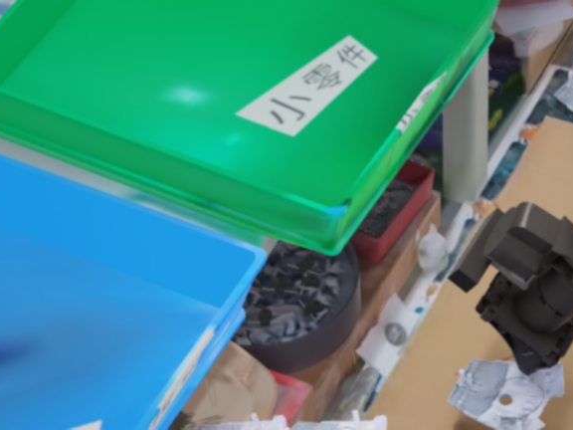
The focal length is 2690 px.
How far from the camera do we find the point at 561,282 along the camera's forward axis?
266.3 centimetres

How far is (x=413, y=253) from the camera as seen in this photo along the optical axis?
304.8cm

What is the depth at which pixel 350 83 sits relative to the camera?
274.4 centimetres

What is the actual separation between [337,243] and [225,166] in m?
0.158

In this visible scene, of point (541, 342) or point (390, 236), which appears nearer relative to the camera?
point (541, 342)

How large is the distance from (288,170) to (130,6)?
0.991 feet

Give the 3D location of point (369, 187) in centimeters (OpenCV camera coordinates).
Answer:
(8.0, -2.6, 259.8)

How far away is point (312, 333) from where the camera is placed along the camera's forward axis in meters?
2.864

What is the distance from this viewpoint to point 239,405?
2813mm

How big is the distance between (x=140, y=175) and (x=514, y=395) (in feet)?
1.583

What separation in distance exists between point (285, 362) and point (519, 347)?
25.6 cm

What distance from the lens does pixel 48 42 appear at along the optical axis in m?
2.807

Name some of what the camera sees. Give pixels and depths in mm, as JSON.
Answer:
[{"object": "pale sheet", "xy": [528, 18], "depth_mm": 3218}]

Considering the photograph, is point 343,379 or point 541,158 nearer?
point 343,379

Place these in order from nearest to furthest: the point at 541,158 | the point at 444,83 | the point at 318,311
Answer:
the point at 444,83
the point at 318,311
the point at 541,158

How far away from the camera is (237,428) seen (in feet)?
8.751

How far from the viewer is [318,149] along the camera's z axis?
2680 mm

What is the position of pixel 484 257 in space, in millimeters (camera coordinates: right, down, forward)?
(201, 43, 2716)
